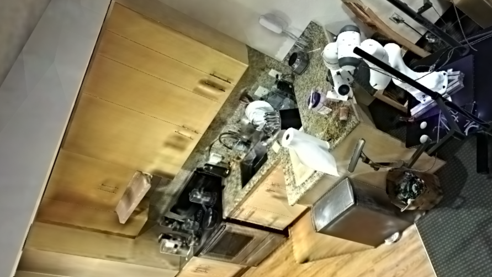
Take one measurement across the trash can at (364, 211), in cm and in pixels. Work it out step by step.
Physical size ~ 77.9 cm
Opposite edges: (317, 200), (412, 224)
Size in the image = sqrt((412 - 317)**2 + (224 - 200)**2) = 98 px
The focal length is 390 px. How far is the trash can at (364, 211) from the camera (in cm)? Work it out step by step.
Depth = focal length * physical size / size in the image = 390 * 77.9 / 98 = 310.0 cm
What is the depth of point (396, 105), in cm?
314.6
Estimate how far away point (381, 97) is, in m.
3.061
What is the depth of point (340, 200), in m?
2.857
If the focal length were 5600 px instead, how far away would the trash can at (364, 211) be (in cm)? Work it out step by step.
Depth = focal length * physical size / size in the image = 5600 * 77.9 / 98 = 4451.4 cm
